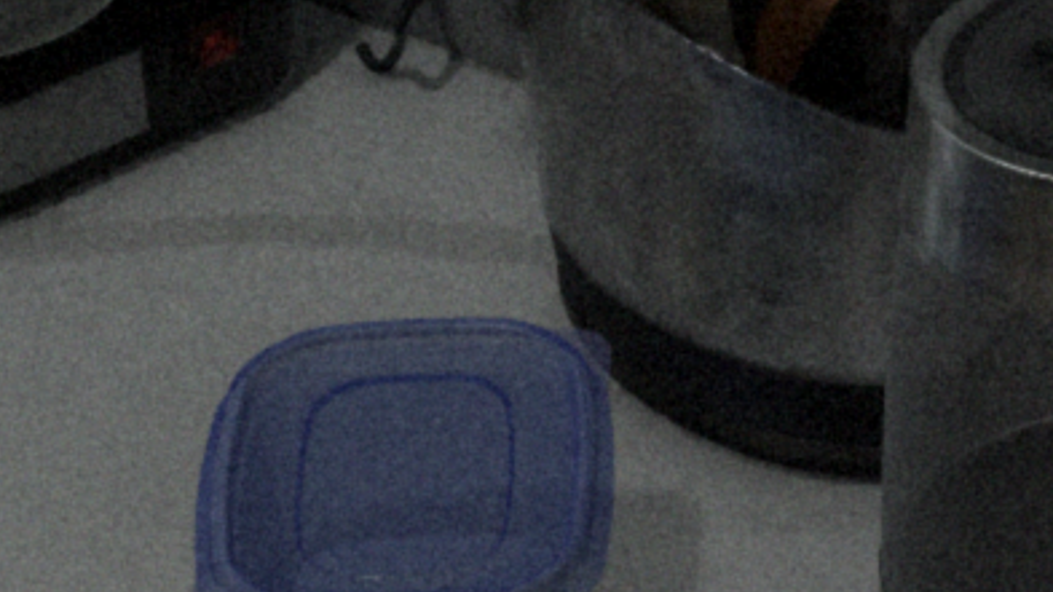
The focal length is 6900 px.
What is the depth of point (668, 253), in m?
2.10
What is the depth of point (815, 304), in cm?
207.5
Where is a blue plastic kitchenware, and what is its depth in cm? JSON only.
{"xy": [483, 504], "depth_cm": 199.9}
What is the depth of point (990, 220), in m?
1.83
